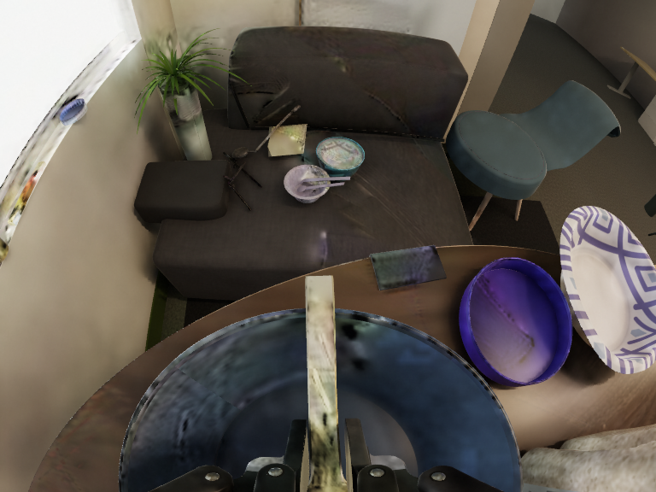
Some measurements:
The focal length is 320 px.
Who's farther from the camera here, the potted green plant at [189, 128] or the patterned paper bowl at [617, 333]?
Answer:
The potted green plant lies farther out.
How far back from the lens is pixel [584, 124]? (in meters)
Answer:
The depth is 1.22m.
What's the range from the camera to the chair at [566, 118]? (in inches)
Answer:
Looks like 51in.
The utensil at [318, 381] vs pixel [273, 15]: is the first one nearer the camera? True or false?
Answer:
true
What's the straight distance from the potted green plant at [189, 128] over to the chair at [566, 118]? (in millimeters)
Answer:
Somewhere around 1820mm.
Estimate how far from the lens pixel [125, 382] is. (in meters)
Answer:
It's roughly 0.16m from the lens.
